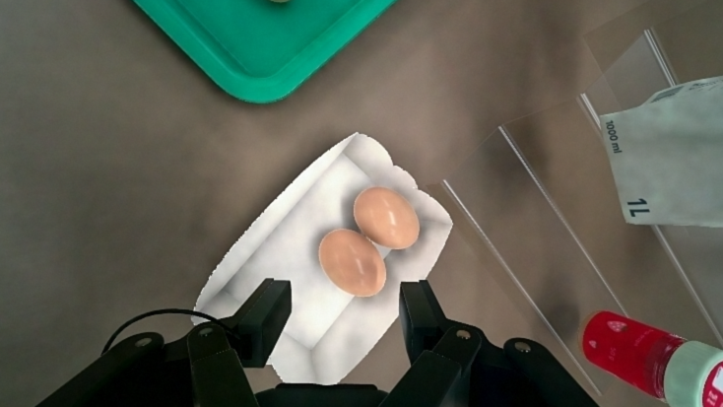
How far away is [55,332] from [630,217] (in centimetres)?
39.4

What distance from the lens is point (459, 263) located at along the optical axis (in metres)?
0.271

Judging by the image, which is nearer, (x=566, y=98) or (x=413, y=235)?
(x=413, y=235)

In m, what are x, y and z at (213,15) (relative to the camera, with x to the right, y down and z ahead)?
(-0.105, -0.134, 0.205)

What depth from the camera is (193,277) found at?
0.212 metres

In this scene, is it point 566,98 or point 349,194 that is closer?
point 349,194

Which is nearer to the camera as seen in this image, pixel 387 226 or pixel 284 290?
pixel 284 290

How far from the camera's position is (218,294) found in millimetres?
210

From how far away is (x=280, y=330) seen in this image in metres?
0.135

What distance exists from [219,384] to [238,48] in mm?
216

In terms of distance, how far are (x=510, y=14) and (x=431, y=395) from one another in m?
0.331

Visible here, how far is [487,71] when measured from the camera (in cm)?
27.0

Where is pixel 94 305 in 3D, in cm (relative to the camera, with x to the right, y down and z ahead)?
(-18.4, 7.1, 19.7)

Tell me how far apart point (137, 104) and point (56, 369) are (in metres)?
0.187

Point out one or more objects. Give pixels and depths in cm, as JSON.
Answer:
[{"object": "red jar", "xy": [624, 357], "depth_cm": 23.4}, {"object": "egg", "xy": [363, 277], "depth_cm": 20.0}]

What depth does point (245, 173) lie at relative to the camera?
0.219 m

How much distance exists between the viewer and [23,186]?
0.605 ft

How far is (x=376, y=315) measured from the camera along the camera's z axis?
0.223 m
